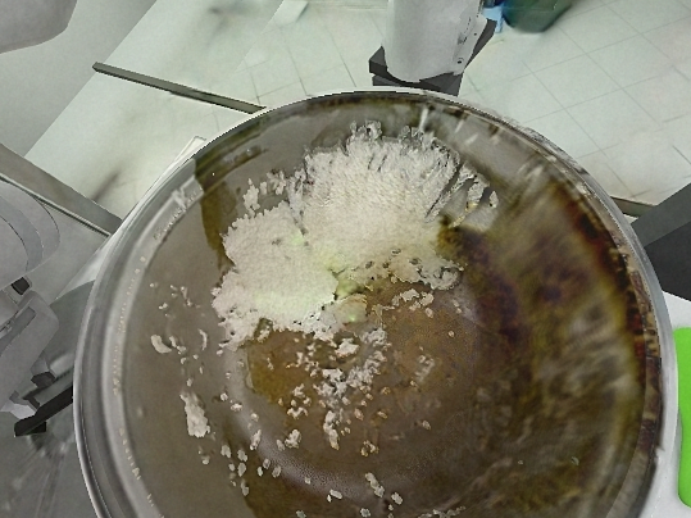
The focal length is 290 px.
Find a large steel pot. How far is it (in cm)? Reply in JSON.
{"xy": [387, 307], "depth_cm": 42.2}
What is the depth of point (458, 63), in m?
0.557
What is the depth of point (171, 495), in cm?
24.9
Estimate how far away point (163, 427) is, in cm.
29.4
